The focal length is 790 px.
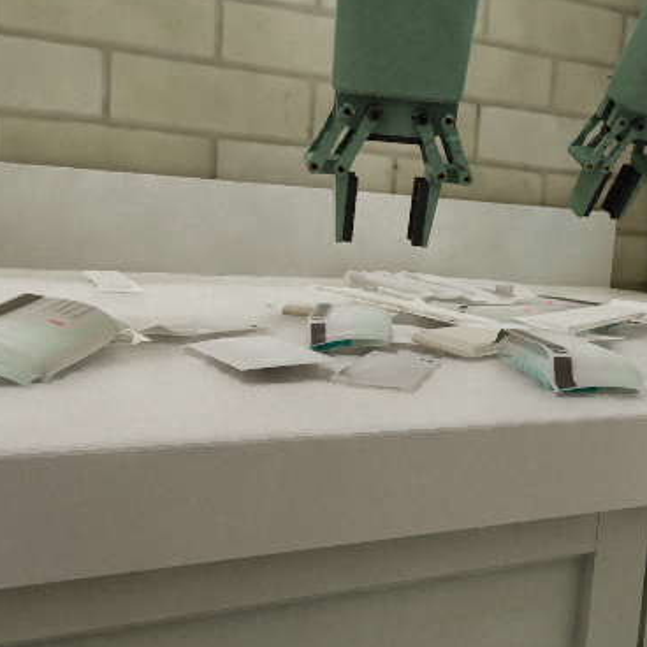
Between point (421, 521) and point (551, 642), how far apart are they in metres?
0.13

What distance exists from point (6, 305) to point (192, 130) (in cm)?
52.2

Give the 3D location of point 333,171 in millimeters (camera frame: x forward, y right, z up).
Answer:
(575, 7, 111)

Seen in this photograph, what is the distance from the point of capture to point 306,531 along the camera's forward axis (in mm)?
247

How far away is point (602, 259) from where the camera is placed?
1023 millimetres

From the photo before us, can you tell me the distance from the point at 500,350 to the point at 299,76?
55.7 cm

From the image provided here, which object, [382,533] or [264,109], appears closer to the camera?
[382,533]

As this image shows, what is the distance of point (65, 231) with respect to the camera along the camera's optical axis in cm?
77.9

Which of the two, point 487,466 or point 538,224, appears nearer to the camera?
point 487,466

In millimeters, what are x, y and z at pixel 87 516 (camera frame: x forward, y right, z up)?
(221, -64, -52)

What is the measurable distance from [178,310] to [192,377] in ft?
0.71

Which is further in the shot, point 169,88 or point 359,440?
point 169,88

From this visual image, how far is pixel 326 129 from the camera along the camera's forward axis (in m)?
0.59

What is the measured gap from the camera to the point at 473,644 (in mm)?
327

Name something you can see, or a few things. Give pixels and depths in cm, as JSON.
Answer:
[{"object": "wrapped beige soap bar", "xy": [435, 338], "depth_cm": 39.2}, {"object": "white sachet", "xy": [273, 356], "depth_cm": 32.5}]

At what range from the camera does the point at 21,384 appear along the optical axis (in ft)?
0.92

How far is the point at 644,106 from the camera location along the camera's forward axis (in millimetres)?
652

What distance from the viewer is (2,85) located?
0.75 metres
